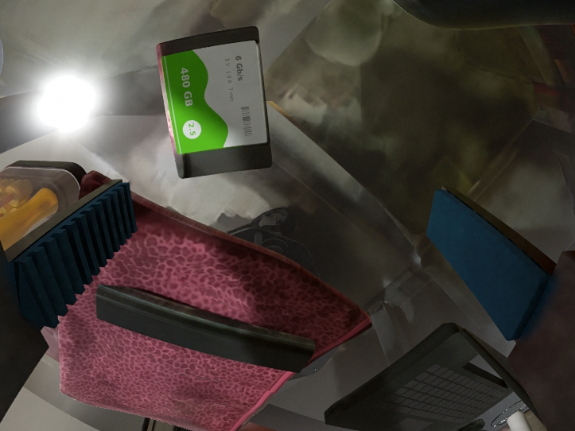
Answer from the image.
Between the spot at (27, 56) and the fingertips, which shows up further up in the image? the spot at (27, 56)
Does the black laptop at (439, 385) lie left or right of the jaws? right
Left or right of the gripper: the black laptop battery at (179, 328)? left
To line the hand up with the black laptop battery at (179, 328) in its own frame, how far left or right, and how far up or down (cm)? left by 9, down by 15
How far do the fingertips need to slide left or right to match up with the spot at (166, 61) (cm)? left by 8
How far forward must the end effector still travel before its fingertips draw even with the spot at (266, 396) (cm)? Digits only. 13
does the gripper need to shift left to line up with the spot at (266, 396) yep
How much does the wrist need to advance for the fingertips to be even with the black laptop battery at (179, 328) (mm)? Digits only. 101
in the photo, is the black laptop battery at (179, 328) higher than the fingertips nope
